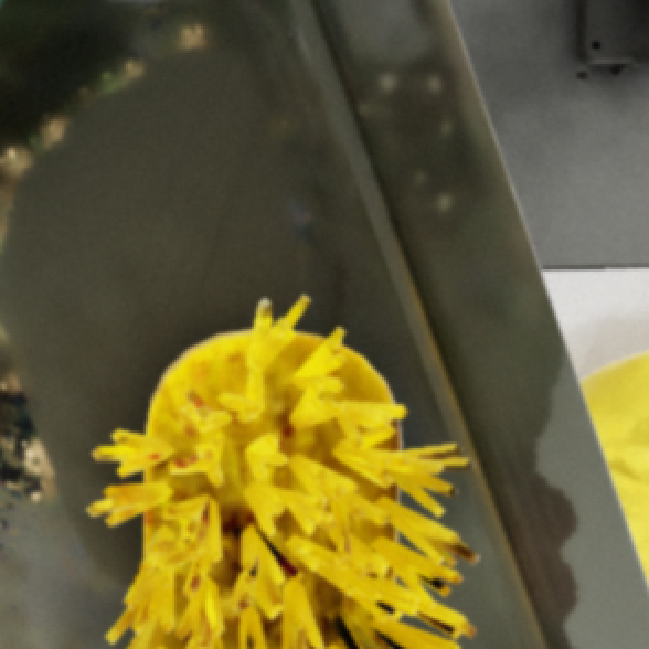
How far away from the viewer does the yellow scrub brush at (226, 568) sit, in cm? 13.8 centimetres
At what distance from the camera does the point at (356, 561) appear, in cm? 12.0 centimetres
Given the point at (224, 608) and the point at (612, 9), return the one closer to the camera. the point at (224, 608)
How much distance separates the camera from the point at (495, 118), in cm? 69.1 centimetres
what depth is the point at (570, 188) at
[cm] 71.0 centimetres
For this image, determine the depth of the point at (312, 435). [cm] 14.0 centimetres
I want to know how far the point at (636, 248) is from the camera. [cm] 72.6 centimetres
